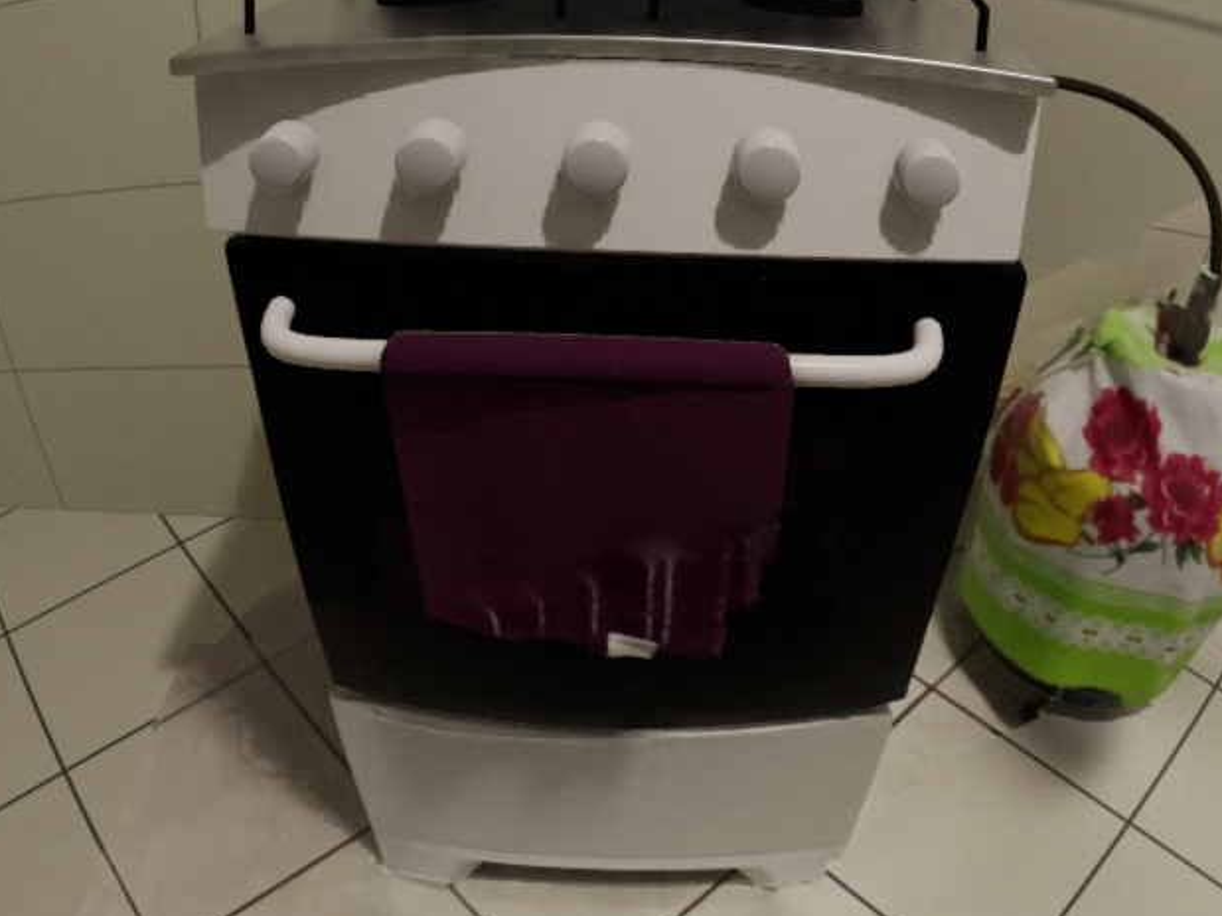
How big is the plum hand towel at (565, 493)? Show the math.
Real size ≈ 23.1 cm
Endpoints: (402, 487), (781, 503)
Size in the image = sqrt((781 - 402)^2 + (503 - 487)^2) = 379 px
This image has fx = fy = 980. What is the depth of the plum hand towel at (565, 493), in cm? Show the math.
Distance from the camera = focal length * real size / size in the image = 980 * 23.1 / 379 = 59.7 cm
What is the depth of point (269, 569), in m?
1.415
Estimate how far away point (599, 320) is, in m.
0.565
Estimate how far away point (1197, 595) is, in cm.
104.4
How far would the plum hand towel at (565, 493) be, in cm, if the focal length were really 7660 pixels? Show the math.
Distance from the camera = focal length * real size / size in the image = 7660 * 23.1 / 379 = 466.9 cm
